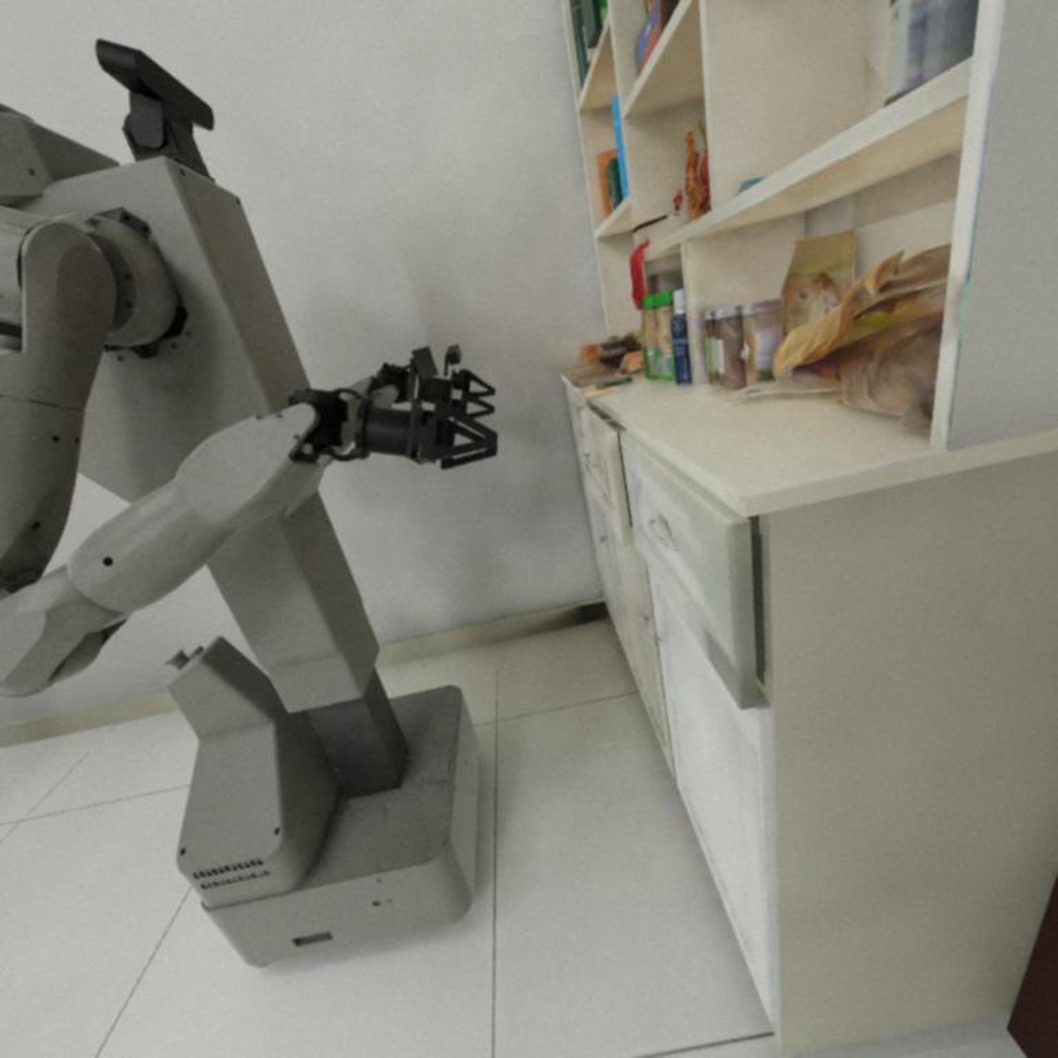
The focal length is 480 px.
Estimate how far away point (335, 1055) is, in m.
0.866
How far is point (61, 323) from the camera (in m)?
0.519
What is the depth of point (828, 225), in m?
0.736
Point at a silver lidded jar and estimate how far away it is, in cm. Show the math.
Location: (766, 321)
Edges: (762, 300), (762, 379)
Size in the image = 379 − 300 = 79 px
Physical size ≈ 11.0 cm
Distance = focal length × physical size ÷ size in the image = 480 × 11.0 ÷ 79 = 66.8 cm
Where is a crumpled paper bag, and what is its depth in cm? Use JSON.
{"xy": [798, 343], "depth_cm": 63.3}
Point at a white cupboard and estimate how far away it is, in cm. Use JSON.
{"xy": [721, 747], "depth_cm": 65.1}
